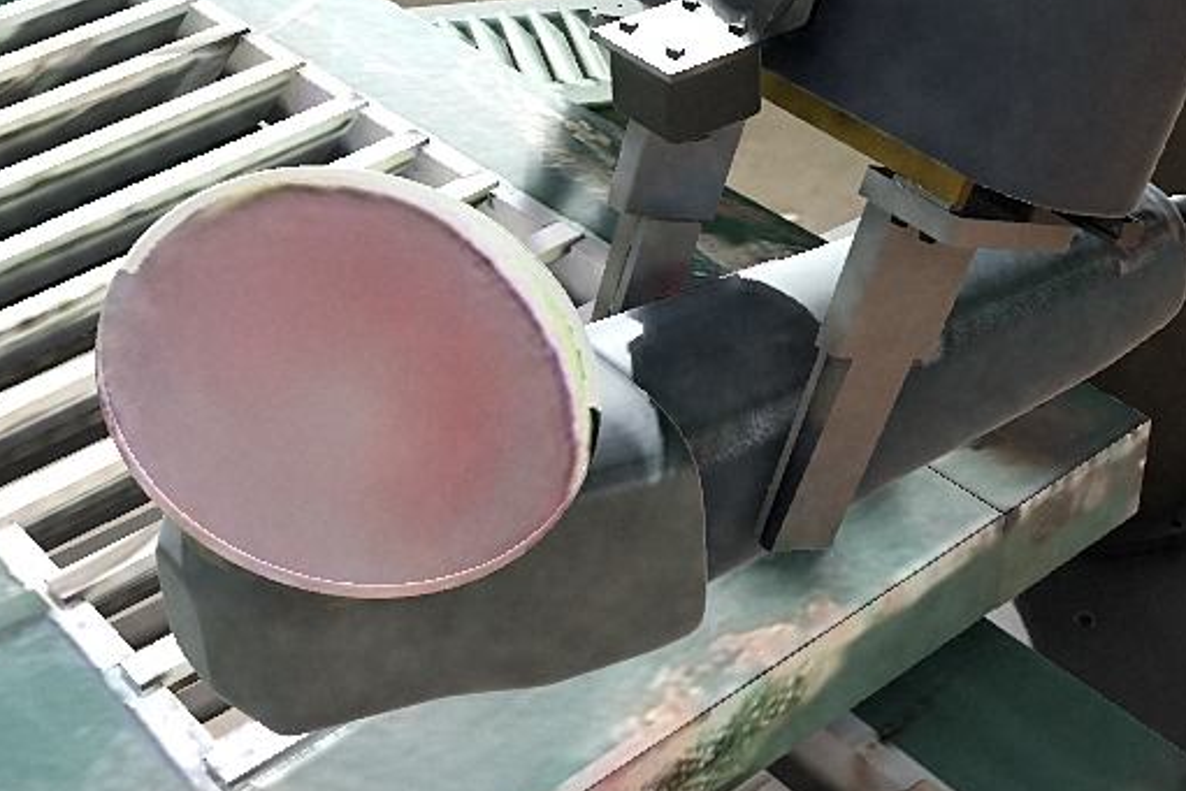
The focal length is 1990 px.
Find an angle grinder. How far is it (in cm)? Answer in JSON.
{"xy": [486, 483], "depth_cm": 36.2}
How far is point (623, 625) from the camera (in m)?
0.422
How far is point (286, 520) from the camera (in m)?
0.347
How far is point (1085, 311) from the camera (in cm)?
48.2
